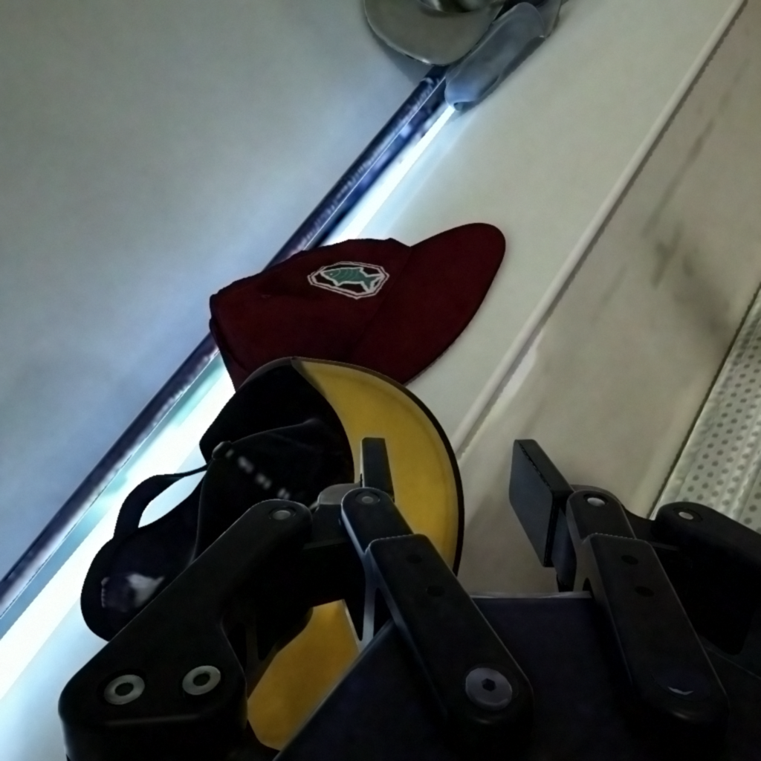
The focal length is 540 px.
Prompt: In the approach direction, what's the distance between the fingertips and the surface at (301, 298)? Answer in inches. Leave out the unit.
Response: 8.9

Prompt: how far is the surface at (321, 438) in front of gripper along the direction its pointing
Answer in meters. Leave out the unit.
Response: 0.150

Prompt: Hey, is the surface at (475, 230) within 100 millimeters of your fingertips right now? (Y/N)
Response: N

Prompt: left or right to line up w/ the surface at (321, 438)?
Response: left

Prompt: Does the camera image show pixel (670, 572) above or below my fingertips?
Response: below

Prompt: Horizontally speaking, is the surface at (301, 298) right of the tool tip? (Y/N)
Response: N

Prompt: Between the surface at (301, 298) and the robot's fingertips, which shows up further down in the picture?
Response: the robot's fingertips

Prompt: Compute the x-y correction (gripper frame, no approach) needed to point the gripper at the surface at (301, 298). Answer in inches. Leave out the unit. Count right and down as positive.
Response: [-2.5, -0.9]

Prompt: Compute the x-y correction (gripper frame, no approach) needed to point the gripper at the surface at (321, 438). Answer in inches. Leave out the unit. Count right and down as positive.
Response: [-1.9, 2.1]

